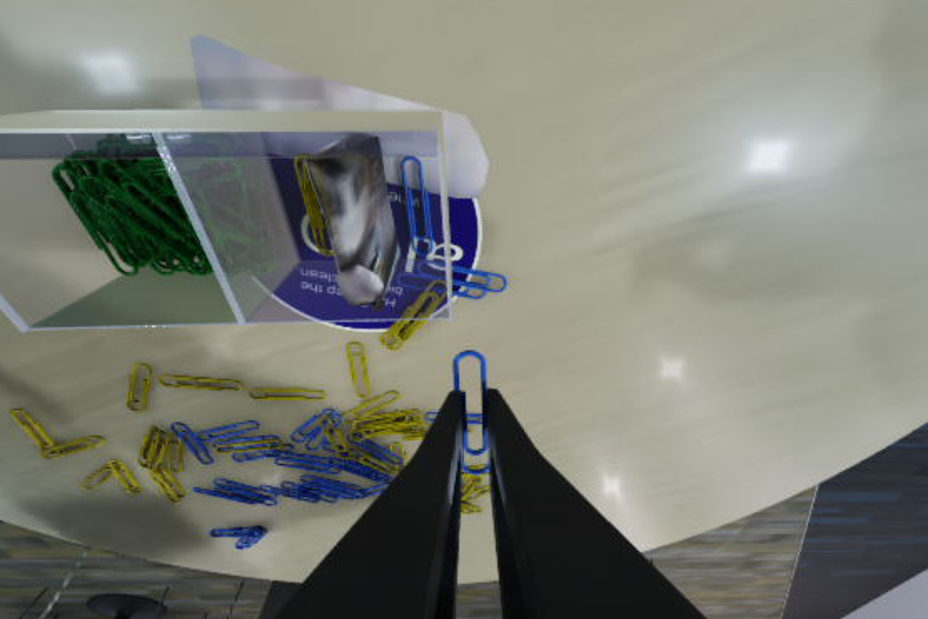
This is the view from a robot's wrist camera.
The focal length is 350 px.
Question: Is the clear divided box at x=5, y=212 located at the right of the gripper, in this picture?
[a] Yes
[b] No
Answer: [b]

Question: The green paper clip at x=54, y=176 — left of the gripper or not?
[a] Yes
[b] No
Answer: [a]

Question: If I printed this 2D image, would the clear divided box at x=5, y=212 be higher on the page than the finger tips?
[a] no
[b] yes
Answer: [b]

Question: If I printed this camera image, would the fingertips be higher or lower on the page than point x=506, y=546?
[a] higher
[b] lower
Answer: [a]

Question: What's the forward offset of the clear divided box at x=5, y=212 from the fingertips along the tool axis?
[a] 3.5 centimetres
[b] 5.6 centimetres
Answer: [b]

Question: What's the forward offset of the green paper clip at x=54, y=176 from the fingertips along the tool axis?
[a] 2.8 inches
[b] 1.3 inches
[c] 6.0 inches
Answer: [a]

